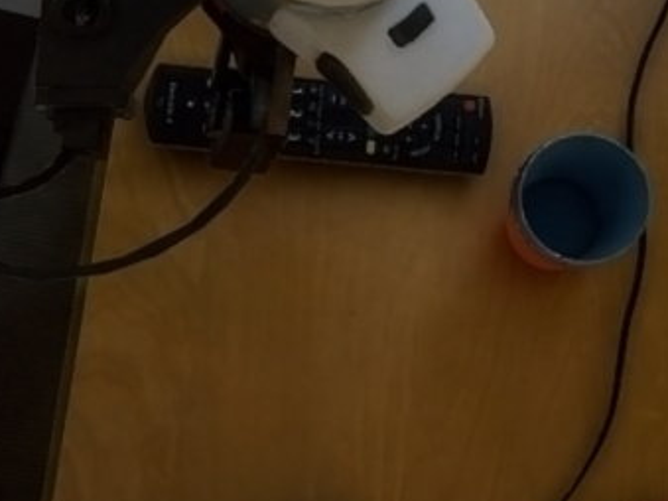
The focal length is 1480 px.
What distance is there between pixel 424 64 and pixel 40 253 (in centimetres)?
113.3

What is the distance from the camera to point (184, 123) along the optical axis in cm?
90.5

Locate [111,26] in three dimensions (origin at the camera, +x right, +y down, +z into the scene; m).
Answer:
(-0.087, -0.088, 0.595)

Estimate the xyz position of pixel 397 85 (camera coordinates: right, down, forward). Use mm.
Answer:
(26, -66, 596)

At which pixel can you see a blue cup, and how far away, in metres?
[611,202], 0.894 metres

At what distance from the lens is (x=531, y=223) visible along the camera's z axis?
3.003 ft

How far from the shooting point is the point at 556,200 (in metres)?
0.919

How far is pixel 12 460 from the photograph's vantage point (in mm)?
1634

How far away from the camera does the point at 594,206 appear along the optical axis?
918mm

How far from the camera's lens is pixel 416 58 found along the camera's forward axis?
599 mm

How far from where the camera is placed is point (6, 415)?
1641mm

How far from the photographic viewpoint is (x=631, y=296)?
0.905m

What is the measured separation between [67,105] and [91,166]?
43.64 inches
